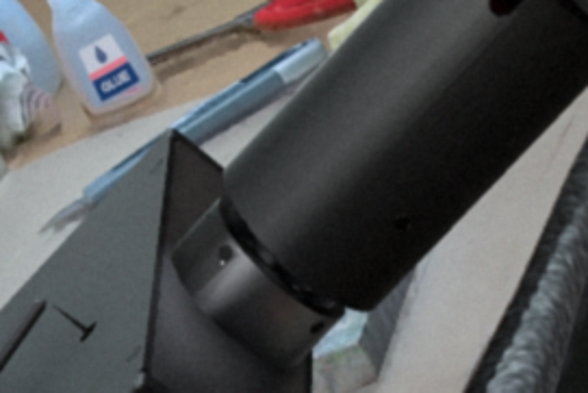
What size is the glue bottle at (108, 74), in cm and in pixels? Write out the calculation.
Actual span ≈ 5.6 cm
Edge pixels: (71, 9), (133, 117)
Span in pixels = √((133 - 71)² + (117 - 9)²) = 125 px
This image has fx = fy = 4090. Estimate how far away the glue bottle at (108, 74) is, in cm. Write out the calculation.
Depth = focal length × actual span / span in pixels = 4090 × 5.6 / 125 = 183.2 cm
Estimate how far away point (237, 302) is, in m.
0.85
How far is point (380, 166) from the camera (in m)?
0.84
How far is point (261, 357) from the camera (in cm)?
85.6
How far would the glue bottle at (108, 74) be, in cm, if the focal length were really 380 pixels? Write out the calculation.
Depth = focal length × actual span / span in pixels = 380 × 5.6 / 125 = 17.0 cm
